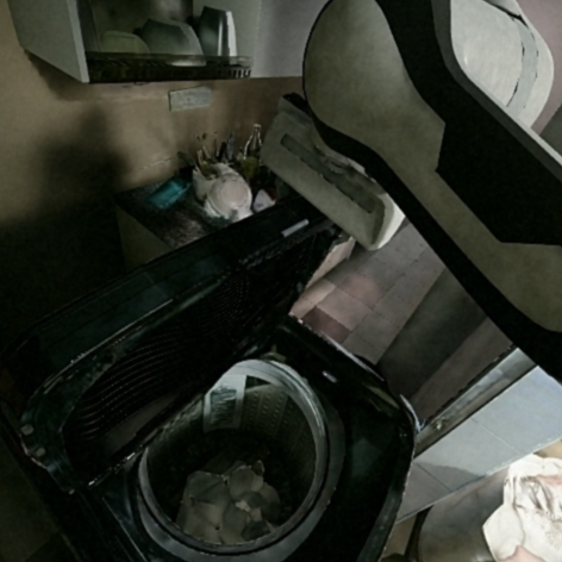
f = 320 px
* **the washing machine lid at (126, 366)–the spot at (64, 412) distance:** 70 millimeters
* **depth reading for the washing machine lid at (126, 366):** 337 millimeters
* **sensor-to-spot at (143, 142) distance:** 1333 millimeters
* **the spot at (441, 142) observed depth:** 152 millimeters
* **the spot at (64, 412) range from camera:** 277 millimeters
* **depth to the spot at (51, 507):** 493 millimeters
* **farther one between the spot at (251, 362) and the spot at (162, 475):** the spot at (162, 475)
